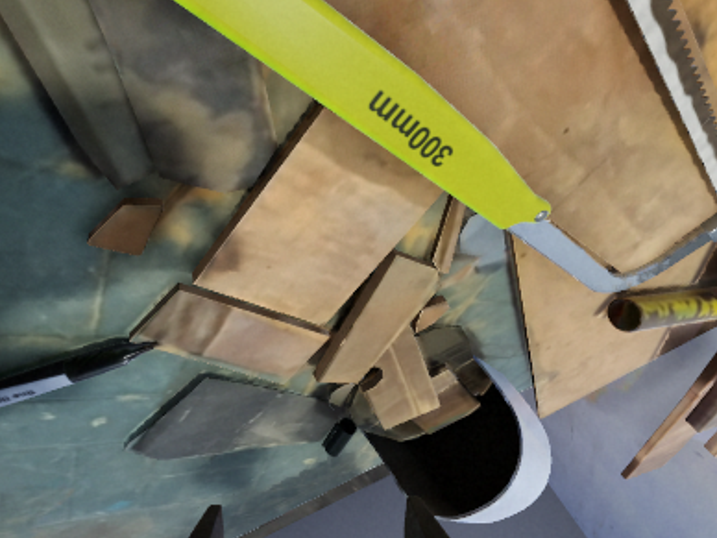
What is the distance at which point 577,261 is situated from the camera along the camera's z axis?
269 mm

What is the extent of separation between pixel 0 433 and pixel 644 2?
34.7 cm

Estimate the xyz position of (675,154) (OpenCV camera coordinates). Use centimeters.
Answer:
(16.7, -6.4, 24.4)

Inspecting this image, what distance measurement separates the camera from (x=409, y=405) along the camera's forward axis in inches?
12.54

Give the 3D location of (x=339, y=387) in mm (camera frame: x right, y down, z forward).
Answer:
(-17, 79, 289)

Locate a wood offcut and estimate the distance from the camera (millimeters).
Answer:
(383,293), 231 millimeters

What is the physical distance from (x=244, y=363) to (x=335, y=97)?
0.159 m

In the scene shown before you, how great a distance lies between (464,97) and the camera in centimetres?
16.4

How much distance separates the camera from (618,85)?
0.633ft

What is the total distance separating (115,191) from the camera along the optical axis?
5.60 inches

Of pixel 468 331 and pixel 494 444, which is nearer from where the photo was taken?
pixel 468 331

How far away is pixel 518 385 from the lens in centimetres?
41.4

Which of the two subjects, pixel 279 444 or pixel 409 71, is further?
pixel 279 444

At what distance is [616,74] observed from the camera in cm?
18.8

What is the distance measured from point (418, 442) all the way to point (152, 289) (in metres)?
0.306

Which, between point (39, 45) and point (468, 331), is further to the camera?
point (468, 331)

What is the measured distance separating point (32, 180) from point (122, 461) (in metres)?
0.208

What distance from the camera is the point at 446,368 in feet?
1.050
